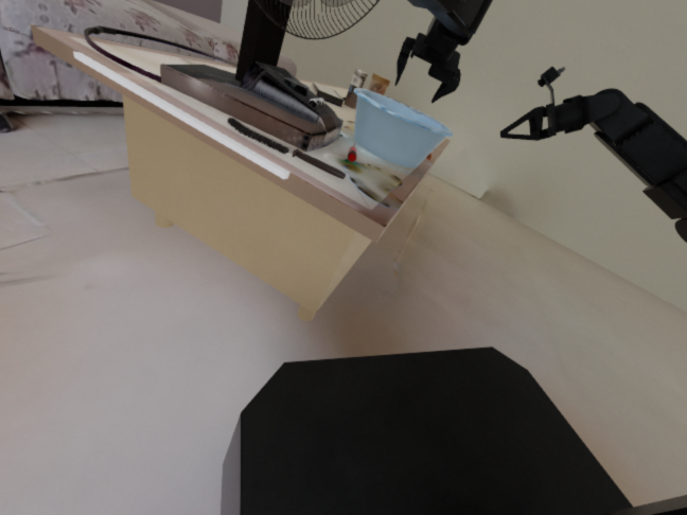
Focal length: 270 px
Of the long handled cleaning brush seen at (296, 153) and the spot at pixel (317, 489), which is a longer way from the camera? the long handled cleaning brush seen at (296, 153)
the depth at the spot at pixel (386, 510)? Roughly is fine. 13 inches
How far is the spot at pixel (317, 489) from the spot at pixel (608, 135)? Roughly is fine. 31 inches
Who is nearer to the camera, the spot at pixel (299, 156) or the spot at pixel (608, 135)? the spot at pixel (299, 156)
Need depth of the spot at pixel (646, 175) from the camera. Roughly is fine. 20 inches
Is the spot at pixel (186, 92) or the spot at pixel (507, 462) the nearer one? the spot at pixel (507, 462)
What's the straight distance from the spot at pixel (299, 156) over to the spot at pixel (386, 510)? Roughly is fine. 20 inches
